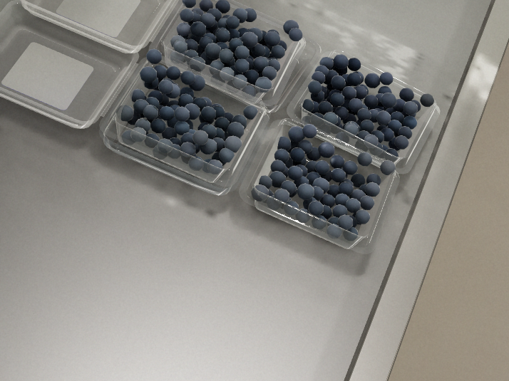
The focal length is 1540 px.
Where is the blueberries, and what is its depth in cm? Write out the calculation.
Pixel: (385, 109)
Endpoints: (313, 73), (416, 126)
Size in pixels = √((416 - 313)² + (126 - 73)²) = 116 px
True size ≈ 10.4 cm
Depth = focal length · true size / size in pixels = 1540 · 10.4 / 116 = 138.1 cm
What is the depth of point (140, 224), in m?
1.218
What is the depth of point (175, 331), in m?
1.155
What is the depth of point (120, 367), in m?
1.115
